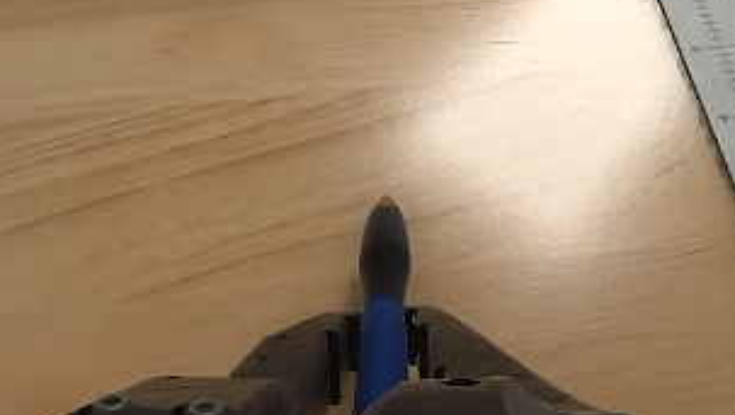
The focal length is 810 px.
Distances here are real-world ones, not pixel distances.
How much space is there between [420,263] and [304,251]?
1.23 inches

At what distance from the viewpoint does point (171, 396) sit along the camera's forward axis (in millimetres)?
90

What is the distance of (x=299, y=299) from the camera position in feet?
0.689

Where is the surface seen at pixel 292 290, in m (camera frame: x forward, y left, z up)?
(0.211, 0.019, -0.021)

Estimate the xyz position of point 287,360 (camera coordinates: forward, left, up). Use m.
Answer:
(0.130, 0.013, -0.024)

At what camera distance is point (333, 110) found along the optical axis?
0.777ft

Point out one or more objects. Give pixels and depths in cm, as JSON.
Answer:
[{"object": "pen", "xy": [384, 336], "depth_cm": 15.0}]

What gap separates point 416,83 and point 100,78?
9.5 centimetres

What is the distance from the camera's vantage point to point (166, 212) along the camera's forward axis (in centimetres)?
22.2

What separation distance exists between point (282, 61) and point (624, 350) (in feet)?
0.420

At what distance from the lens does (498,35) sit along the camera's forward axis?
249 millimetres

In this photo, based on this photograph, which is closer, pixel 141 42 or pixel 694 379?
pixel 694 379

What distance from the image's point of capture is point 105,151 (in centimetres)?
23.1

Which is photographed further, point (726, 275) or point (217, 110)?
point (217, 110)

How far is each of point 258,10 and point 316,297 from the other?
9.9cm

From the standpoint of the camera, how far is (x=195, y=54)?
247 mm

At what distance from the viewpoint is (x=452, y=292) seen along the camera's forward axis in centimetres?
21.0
